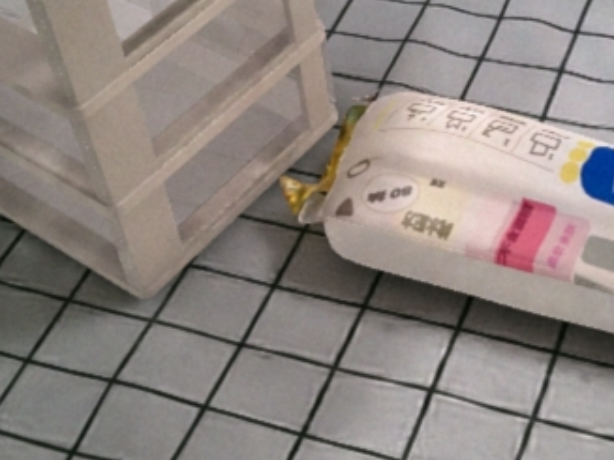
Measured from the camera, the white wipes package at column 489, row 190 is 56.7 cm away.
The estimated depth of the point at column 291, row 66 from the camera is 62.5 cm.
Straight-line distance, the point at column 534, row 181 to the white wipes package at column 489, row 190: 2.2 cm.
From the point at column 115, row 184 to the point at column 291, row 66 it is 12.1 cm.
The point at column 534, row 181 has a depth from the camera of 56.3 cm.
In this image, the depth of the point at column 115, row 184 is roughly 55.7 cm.
In this image, the depth of the point at column 348, row 391 is roughly 56.2 cm.
